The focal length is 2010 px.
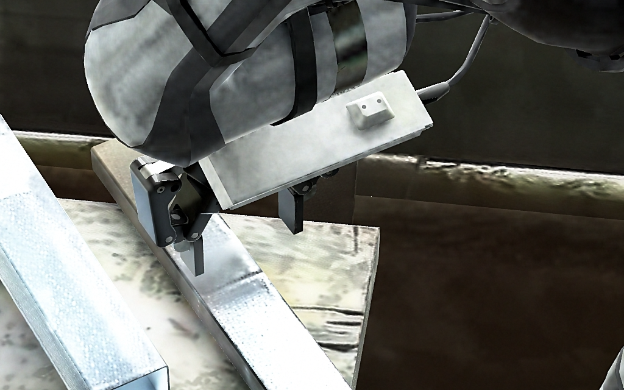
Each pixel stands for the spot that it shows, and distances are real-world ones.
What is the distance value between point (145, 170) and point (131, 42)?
0.24m

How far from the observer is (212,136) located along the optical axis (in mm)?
1022

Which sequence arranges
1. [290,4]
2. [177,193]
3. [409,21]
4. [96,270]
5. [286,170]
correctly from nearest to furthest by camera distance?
[290,4] → [409,21] → [286,170] → [177,193] → [96,270]

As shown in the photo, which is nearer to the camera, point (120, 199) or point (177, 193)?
point (177, 193)

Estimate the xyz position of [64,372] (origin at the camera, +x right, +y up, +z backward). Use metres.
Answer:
(-0.165, -0.118, -1.339)

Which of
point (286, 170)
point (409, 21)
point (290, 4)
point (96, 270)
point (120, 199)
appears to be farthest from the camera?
point (120, 199)

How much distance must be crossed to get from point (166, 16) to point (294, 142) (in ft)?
0.67

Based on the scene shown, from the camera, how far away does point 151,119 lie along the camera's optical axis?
3.314 feet

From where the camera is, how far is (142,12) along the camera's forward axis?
0.98 m

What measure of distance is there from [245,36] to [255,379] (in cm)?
45.3

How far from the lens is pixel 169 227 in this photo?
49.39 inches

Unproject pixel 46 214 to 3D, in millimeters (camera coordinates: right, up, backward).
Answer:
(-184, -13, -1396)

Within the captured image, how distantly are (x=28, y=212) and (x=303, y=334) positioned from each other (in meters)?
0.21

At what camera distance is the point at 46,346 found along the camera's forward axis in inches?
53.60

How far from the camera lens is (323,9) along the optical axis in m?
1.03

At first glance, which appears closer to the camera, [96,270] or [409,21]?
[409,21]

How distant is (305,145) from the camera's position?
1147mm

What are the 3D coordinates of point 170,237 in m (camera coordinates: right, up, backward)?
(-0.089, -0.027, -1.261)

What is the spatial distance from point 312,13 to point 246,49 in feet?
0.29

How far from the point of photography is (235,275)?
4.564 feet

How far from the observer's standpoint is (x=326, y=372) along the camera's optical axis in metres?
1.33

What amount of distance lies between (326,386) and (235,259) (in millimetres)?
128

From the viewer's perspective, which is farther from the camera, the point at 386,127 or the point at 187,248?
the point at 187,248
